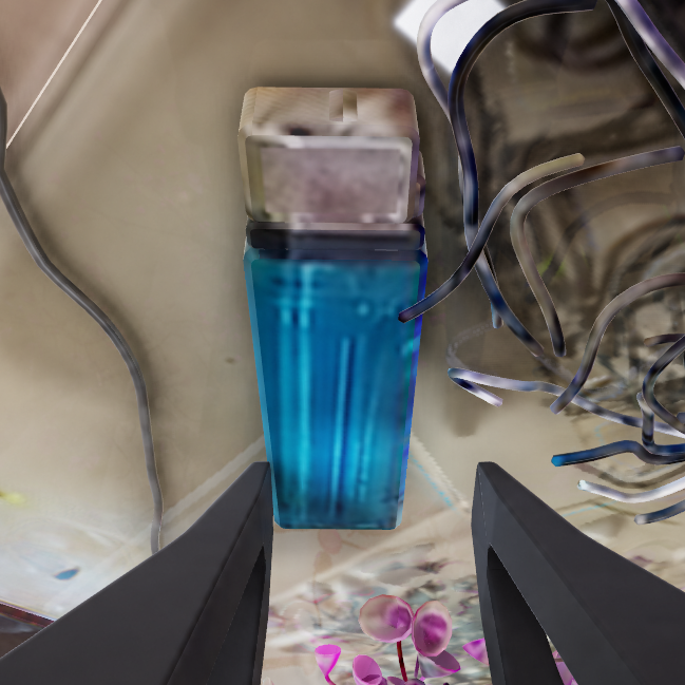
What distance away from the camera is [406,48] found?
93 mm

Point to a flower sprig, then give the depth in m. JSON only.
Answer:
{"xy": [436, 631], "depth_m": 0.167}

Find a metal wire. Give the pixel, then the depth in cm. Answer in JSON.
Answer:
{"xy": [456, 377], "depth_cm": 12.7}

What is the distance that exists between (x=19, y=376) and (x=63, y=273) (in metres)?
0.03

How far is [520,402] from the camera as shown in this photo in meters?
0.14

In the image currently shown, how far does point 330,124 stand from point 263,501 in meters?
0.06

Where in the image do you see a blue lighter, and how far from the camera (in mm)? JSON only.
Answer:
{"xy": [344, 443], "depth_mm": 127}

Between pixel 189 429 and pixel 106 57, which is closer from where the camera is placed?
pixel 106 57

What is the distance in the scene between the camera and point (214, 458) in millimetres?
150

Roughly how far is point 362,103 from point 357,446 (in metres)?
0.06

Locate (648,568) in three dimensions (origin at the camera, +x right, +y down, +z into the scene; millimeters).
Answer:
(71, 53, 180)

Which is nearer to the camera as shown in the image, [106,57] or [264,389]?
[106,57]

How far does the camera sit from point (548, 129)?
0.328 feet

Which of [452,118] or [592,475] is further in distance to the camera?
[592,475]

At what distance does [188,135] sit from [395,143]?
1.14 inches

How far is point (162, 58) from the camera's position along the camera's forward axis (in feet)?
0.31

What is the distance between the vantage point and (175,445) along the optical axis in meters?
0.15

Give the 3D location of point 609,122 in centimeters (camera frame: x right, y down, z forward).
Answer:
(3.4, -2.8, 9.9)

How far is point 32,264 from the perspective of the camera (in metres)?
0.12

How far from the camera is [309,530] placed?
0.17 metres
